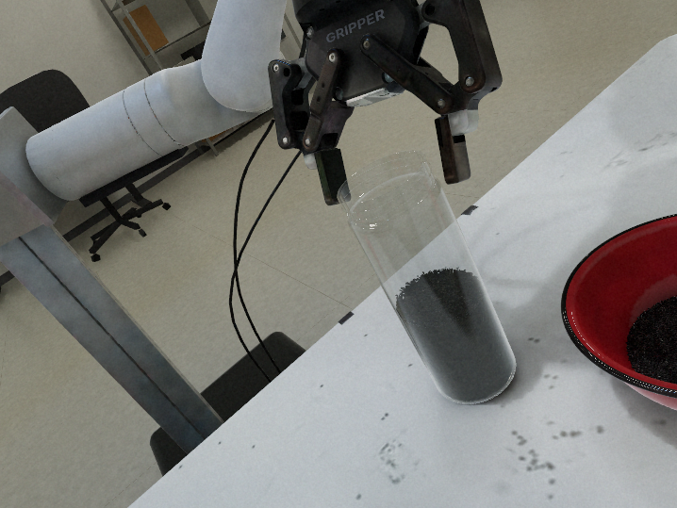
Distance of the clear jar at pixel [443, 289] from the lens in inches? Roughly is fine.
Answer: 13
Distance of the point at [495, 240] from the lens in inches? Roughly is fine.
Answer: 21
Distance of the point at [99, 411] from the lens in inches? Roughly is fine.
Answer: 69
